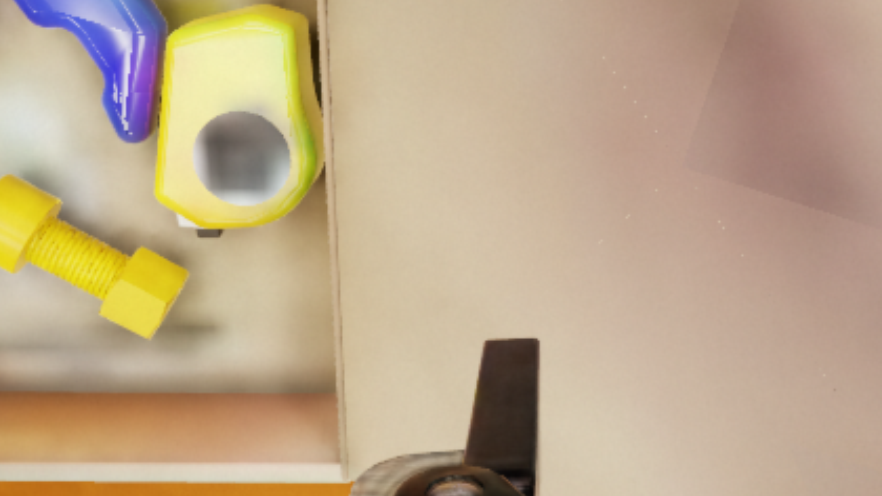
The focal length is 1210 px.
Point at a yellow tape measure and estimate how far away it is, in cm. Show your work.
Position in the image: (236, 175)
Edge pixels: (240, 8), (240, 226)
Apparent size = 226 - 8 = 218 px
Actual size ~ 6.9 cm
Distance = focal length * actual size / apparent size = 1210 * 6.9 / 218 = 38.3 cm
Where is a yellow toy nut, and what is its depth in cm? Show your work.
Position in the image: (156, 291)
Edge pixels: (123, 326), (164, 258)
Apparent size = sqrt((164 - 123)**2 + (326 - 258)**2) = 79 px
Actual size ~ 2.5 cm
Distance = focal length * actual size / apparent size = 1210 * 2.5 / 79 = 38.3 cm
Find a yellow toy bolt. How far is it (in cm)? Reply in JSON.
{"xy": [3, 228], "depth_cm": 38.4}
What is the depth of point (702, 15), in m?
0.275
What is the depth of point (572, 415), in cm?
32.5
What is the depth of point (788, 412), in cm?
28.5
